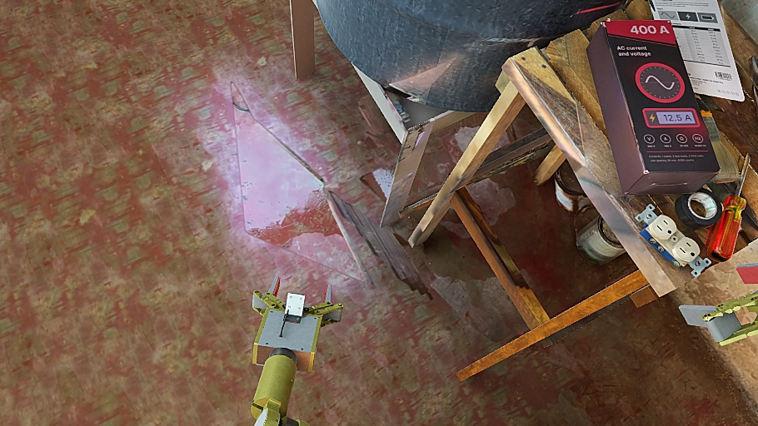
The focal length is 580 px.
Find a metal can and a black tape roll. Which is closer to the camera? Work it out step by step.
Metal can: at (591, 254), depth ≈ 155.5 cm
Black tape roll: at (712, 216), depth ≈ 77.4 cm
Compare the depths: 77.4 < 155.5
Closer: black tape roll
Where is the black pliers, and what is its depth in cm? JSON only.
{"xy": [757, 70], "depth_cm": 86.2}
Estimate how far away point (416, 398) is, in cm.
143.6
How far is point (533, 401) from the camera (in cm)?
145.2
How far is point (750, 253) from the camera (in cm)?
128.3
